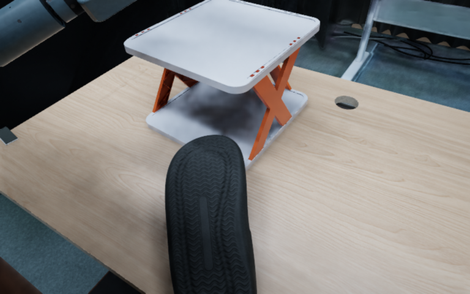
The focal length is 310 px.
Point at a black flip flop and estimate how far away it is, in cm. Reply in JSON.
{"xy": [217, 238], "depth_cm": 39.3}
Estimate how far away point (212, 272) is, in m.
0.37
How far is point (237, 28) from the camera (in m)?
0.54
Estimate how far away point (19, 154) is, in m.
0.58
